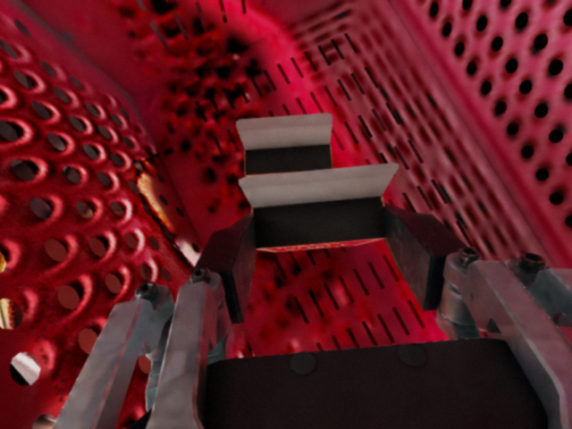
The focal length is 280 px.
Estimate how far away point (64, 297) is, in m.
0.17
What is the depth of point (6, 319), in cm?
14.0
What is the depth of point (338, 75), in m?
0.28
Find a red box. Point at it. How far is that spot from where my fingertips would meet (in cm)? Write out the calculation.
Where the fingertips would meet: at (315, 209), depth: about 14.0 cm
Red box: at (344, 217), depth: about 12.3 cm
Forward = object depth - fingertip depth = 12.3 - 14.0 = -1.7 cm
Right of the fingertips: about 1.2 cm
Down from the fingertips: about 0.4 cm
Total distance = sqrt(forward^2 + right^2 + down^2) = sqrt((-1.7)^2 + 1.2^2 + 0.4^2) = 2.1 cm
